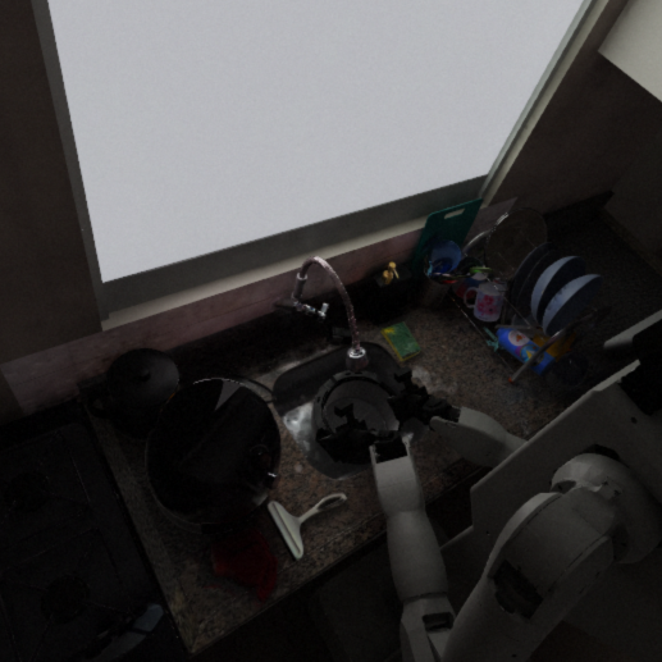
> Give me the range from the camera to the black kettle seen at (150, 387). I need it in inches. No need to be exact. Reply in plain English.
It's roughly 45 inches from the lens.
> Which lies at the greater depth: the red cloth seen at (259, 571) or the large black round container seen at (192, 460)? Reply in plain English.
Farther: the red cloth
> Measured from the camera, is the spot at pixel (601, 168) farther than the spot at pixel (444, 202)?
Yes
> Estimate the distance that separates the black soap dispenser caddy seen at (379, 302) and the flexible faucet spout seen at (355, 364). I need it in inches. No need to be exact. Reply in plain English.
It comes to 14 inches.
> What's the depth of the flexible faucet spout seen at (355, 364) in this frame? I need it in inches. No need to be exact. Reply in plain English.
Its depth is about 49 inches.
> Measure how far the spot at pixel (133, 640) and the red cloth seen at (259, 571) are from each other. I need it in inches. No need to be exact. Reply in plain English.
~10 inches
